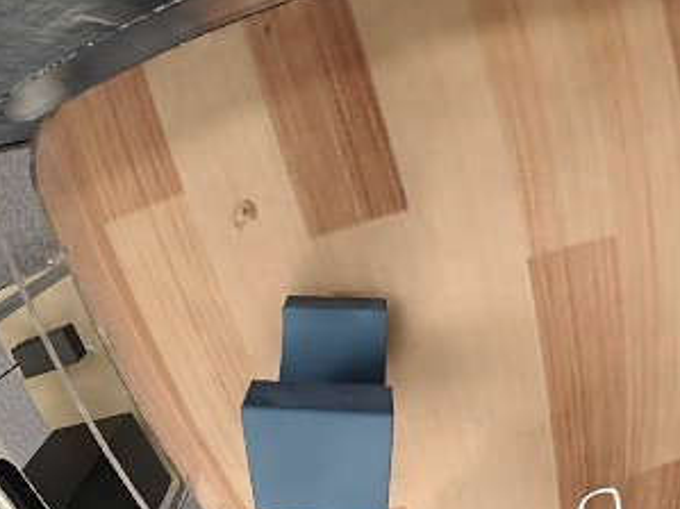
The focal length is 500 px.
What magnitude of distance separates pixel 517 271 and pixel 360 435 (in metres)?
0.078

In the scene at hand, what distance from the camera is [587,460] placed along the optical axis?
0.162 meters

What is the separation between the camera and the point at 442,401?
0.519ft

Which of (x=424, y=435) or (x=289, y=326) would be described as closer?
(x=289, y=326)

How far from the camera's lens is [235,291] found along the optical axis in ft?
0.497

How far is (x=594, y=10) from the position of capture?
0.120 meters

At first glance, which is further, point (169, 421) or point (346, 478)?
point (169, 421)

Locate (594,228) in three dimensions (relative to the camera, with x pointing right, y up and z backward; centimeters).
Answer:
(7.7, 1.0, -13.8)

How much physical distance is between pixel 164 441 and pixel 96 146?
0.352ft

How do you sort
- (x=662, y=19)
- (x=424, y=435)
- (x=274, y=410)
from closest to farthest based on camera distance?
(x=274, y=410) < (x=662, y=19) < (x=424, y=435)

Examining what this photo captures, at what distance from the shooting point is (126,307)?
0.510ft

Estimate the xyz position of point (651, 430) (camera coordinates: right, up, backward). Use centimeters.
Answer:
(12.0, -6.6, -15.7)

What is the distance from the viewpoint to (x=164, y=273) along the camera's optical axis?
0.496 feet

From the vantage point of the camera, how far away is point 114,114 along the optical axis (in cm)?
13.8

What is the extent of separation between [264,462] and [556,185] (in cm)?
10.9

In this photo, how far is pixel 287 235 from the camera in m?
0.146

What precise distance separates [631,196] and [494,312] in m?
0.057
